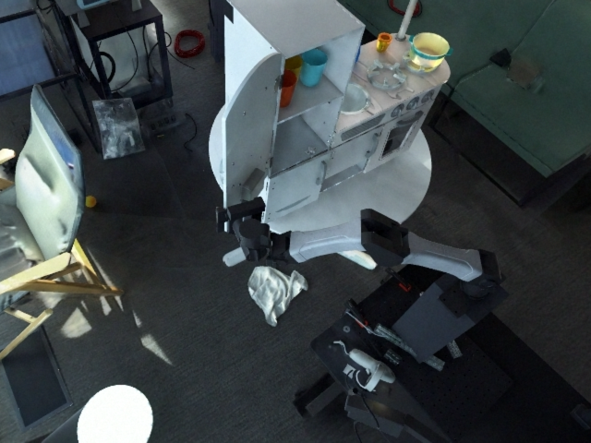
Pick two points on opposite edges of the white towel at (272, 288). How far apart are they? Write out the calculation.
Real size ~ 26.3 cm
Edges: (253, 271), (289, 303)
Size in pixels = sqrt((289 - 253)**2 + (303 - 271)**2) = 48 px
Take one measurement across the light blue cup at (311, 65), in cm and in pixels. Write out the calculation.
Real size ~ 10.5 cm
Edges: (305, 84), (317, 49)
Size in pixels = sqrt((317 - 305)**2 + (84 - 49)**2) = 37 px
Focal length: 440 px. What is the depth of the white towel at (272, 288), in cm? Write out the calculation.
Distance = focal length * real size / size in pixels = 440 * 26.3 / 48 = 241.1 cm
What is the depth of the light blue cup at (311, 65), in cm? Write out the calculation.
Distance = focal length * real size / size in pixels = 440 * 10.5 / 37 = 124.9 cm
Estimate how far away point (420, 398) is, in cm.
138.2
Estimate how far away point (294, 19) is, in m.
1.120
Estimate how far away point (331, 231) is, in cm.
101.2
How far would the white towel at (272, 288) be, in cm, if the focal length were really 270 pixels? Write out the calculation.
Distance = focal length * real size / size in pixels = 270 * 26.3 / 48 = 147.9 cm
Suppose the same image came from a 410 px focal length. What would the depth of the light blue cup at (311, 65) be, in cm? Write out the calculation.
Distance = focal length * real size / size in pixels = 410 * 10.5 / 37 = 116.4 cm
